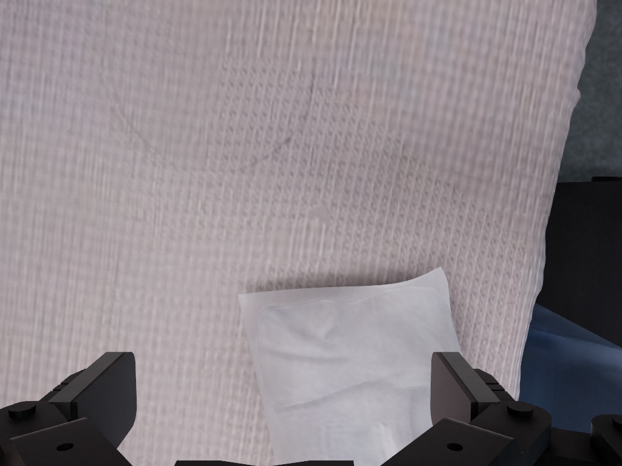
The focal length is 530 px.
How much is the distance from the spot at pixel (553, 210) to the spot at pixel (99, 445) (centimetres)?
59.0 centimetres
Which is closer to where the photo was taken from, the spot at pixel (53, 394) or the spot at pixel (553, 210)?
the spot at pixel (53, 394)
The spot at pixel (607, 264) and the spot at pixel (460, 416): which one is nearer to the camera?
the spot at pixel (460, 416)
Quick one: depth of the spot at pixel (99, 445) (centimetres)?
8.3 centimetres
